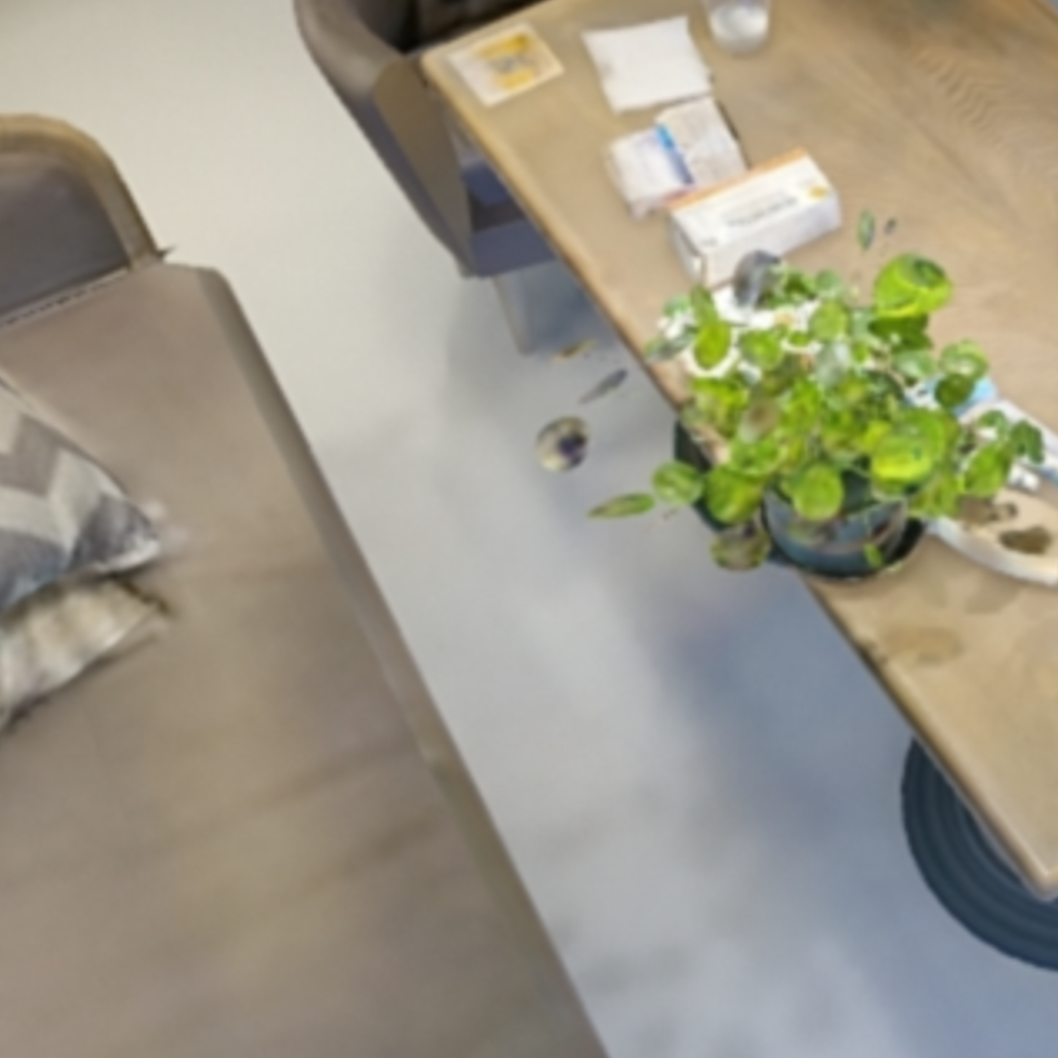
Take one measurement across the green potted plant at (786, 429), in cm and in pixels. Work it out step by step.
Real size ≈ 29.6 cm
Endpoints: (700, 284), (867, 566)
Size in the image = √((867 - 700)² + (566 - 284)²) = 328 px
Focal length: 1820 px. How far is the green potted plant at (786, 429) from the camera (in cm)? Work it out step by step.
Depth = focal length × real size / size in the image = 1820 × 29.6 / 328 = 164.2 cm
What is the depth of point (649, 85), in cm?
200.8
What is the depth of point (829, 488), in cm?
140.8
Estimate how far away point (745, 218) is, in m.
1.821
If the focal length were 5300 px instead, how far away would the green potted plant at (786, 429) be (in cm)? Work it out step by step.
Depth = focal length × real size / size in the image = 5300 × 29.6 / 328 = 478.3 cm
